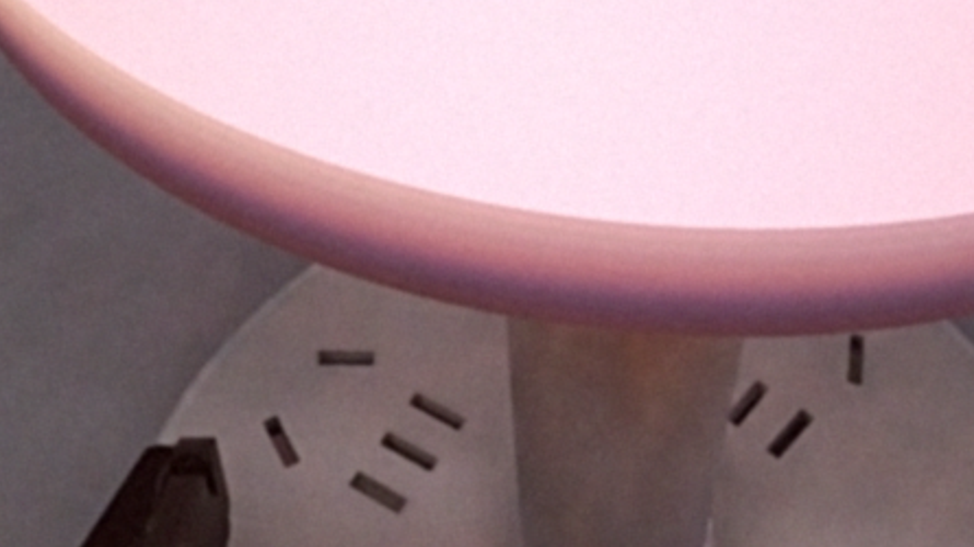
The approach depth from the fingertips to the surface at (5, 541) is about 0.042 metres.
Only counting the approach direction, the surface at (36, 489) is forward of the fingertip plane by 0.050 metres.
